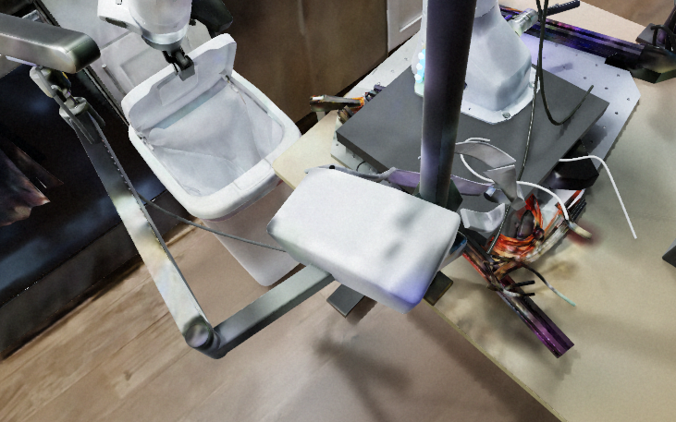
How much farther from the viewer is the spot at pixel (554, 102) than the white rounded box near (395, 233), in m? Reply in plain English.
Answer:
That's about 0.36 metres.
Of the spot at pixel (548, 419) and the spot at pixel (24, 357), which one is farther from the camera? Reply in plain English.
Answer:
The spot at pixel (24, 357).
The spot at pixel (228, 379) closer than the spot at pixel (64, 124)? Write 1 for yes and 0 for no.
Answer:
0
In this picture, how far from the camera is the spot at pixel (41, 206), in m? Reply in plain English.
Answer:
I'd say 1.21 metres.
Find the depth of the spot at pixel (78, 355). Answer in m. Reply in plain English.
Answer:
1.47 metres.
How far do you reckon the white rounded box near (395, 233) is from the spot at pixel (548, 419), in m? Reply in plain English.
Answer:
They're about 1.12 metres apart.
